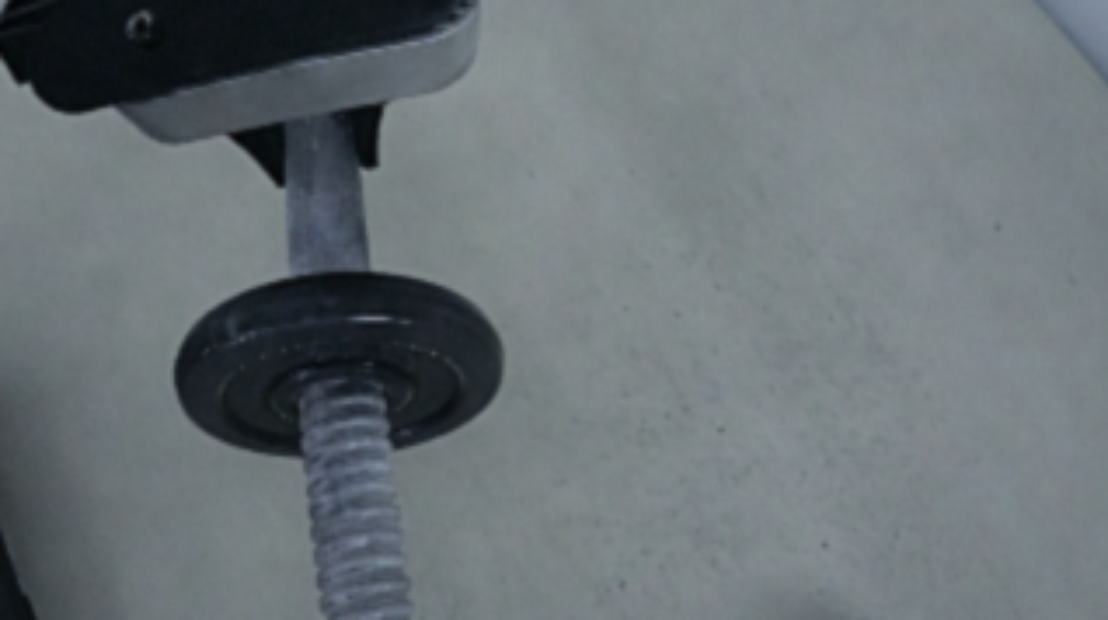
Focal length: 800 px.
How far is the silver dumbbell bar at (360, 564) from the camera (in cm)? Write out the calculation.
Real size ≈ 2.3 cm
Edge pixels: (317, 571), (407, 557)
Apparent size = sqrt((407 - 317)^2 + (571 - 557)^2) = 91 px
Distance = focal length * real size / apparent size = 800 * 2.3 / 91 = 20.2 cm
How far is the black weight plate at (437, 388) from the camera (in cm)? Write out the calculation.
Real size ≈ 8.7 cm
Edge pixels: (175, 379), (504, 346)
Apparent size = sqrt((504 - 175)^2 + (379 - 346)^2) = 331 px
Distance = focal length * real size / apparent size = 800 * 8.7 / 331 = 21.0 cm
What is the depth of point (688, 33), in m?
0.419
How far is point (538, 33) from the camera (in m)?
0.419
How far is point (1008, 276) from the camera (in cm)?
37.2
